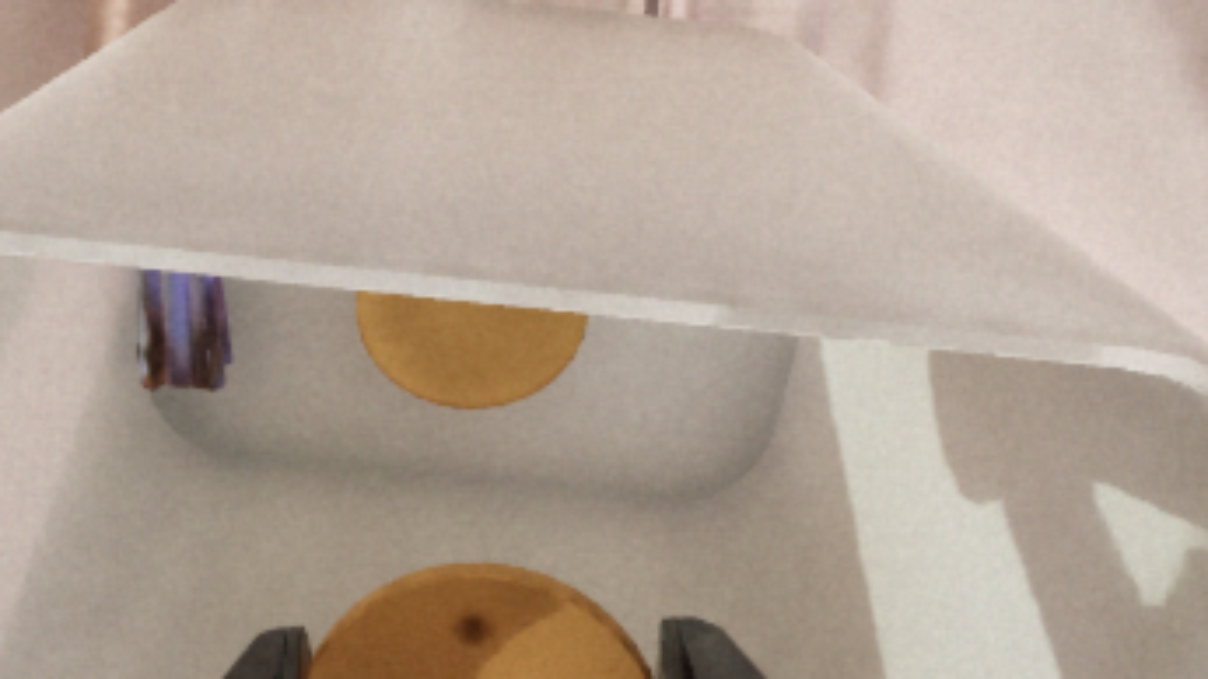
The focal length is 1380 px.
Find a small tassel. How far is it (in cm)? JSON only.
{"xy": [173, 323], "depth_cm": 15.3}
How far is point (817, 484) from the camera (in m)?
0.15
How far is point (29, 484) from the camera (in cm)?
13.1
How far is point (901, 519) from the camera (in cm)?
13.3
